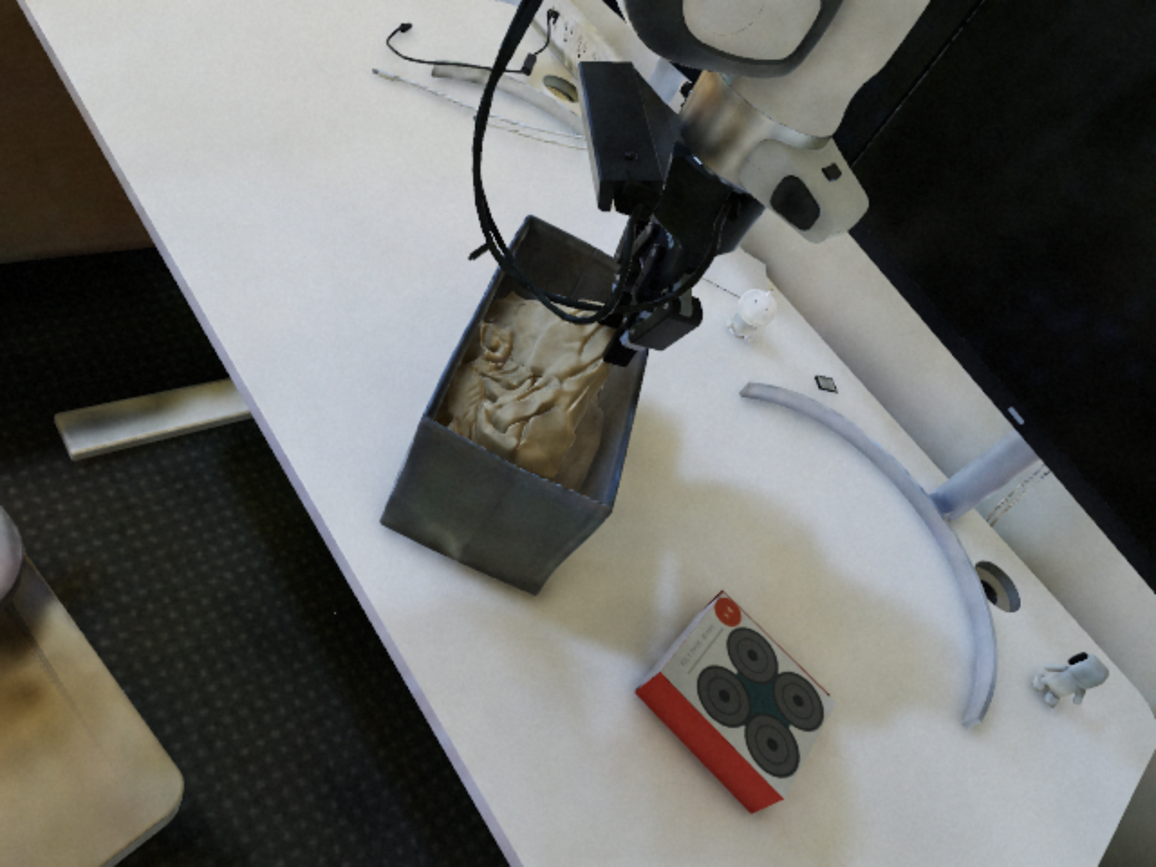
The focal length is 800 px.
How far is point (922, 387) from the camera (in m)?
1.017
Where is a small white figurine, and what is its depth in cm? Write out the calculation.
Position in the image: (750, 316)
Endpoints: (731, 333), (771, 294)
Size in the image = √((771 - 731)² + (333 - 294)²) = 56 px
Actual size ≈ 6.8 cm
Distance = focal length × actual size / size in the image = 800 × 6.8 / 56 = 97.1 cm
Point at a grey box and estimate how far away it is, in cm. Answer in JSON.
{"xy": [443, 472], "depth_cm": 57.2}
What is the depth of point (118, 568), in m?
1.297
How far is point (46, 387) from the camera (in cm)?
142.9
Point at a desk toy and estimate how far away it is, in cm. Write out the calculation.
Position in the image: (1068, 681)
Endpoints: (1045, 700), (1094, 655)
Size in the image = √((1094 - 1045)² + (700 - 655)²) = 67 px
Actual size ≈ 7.0 cm
Distance = focal length × actual size / size in the image = 800 × 7.0 / 67 = 83.6 cm
